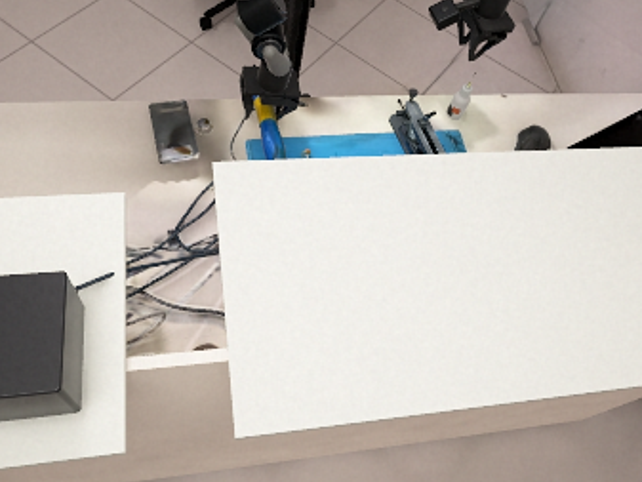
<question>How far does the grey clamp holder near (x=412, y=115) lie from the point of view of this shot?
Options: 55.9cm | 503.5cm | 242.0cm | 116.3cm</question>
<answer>116.3cm</answer>
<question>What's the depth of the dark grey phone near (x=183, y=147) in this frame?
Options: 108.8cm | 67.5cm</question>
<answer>108.8cm</answer>
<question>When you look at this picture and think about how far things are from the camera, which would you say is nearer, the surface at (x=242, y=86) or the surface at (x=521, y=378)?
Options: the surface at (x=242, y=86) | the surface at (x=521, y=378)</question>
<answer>the surface at (x=521, y=378)</answer>
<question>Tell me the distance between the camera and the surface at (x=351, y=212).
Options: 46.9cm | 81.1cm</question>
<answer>81.1cm</answer>
